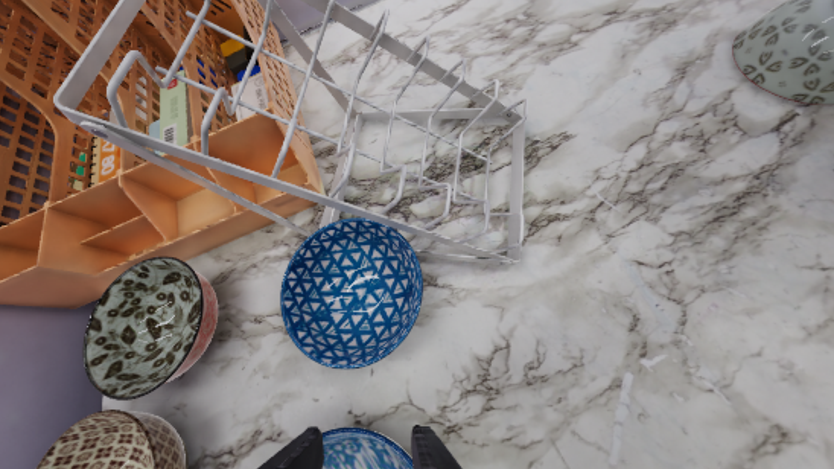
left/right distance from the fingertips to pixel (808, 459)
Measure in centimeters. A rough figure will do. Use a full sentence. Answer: To be in line with pixel (808, 459), the fingertips should slide 28 centimetres right.
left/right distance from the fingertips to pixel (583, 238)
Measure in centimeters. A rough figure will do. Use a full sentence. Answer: To be in line with pixel (583, 238), the fingertips should slide 18 centimetres right.
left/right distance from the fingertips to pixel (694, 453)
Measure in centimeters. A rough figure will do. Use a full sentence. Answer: To be in line with pixel (694, 453), the fingertips should slide 22 centimetres right.
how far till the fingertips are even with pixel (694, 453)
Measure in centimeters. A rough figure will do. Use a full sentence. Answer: The fingertips would draw level with pixel (694, 453) after a forward move of 6 centimetres.
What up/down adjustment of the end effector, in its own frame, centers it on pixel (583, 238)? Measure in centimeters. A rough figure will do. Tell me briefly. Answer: Move 1 centimetre down.
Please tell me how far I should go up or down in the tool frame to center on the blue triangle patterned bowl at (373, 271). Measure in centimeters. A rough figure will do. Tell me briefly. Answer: The gripper should go 5 centimetres down.
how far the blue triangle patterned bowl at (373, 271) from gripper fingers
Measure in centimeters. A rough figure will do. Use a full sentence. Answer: The distance separating the blue triangle patterned bowl at (373, 271) from the fingertips is 18 centimetres.
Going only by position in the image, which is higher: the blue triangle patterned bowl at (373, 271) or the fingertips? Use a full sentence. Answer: In the image, the blue triangle patterned bowl at (373, 271) appears higher than the fingertips.
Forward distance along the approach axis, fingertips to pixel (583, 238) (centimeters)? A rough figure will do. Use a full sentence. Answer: The axial distance from the jaws to pixel (583, 238) is 17 centimetres.
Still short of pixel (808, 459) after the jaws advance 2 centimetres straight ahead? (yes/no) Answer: yes
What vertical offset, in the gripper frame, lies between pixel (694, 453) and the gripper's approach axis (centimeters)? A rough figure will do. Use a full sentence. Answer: Looking through the wrist camera, the vertical separation between the gripper's forward line and pixel (694, 453) is 12 centimetres down.
